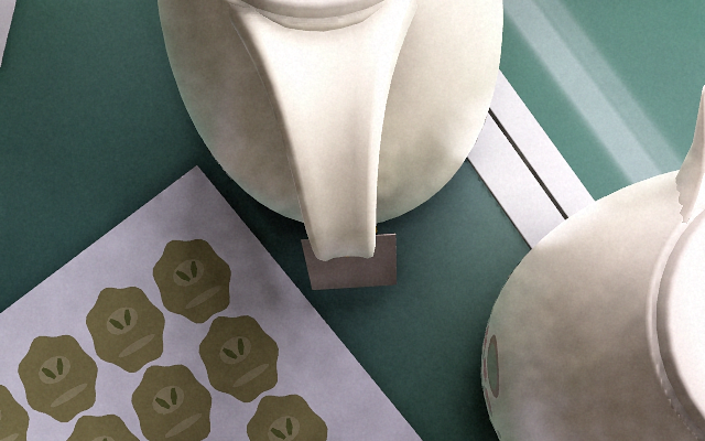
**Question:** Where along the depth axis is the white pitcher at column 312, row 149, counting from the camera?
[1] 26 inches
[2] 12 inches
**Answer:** [2] 12 inches

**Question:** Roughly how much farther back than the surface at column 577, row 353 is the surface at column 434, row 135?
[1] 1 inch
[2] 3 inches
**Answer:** [2] 3 inches

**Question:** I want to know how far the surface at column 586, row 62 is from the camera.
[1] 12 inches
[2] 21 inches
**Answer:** [2] 21 inches

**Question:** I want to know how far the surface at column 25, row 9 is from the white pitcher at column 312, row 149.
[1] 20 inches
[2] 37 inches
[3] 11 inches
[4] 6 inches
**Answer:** [3] 11 inches

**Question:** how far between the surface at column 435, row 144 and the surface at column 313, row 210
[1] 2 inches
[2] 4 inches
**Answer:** [2] 4 inches

